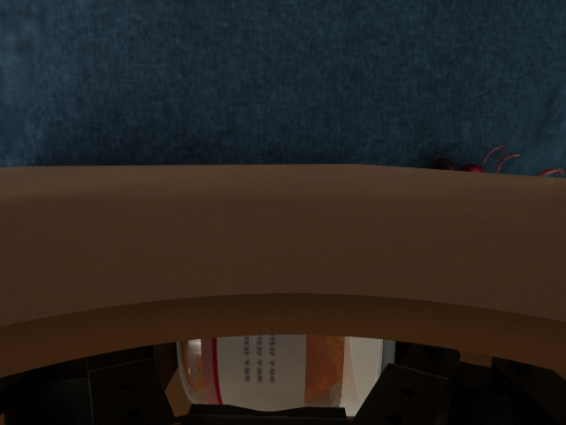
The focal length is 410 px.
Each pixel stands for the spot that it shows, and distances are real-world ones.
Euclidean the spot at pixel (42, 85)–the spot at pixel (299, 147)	6.4 inches
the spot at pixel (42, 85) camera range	9.7 inches
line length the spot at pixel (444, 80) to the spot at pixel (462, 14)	1.7 inches
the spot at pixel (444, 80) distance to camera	10.9 inches
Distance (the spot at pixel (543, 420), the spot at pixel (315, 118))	8.6 inches
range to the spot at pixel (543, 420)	3.1 inches
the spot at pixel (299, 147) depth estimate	10.7 inches
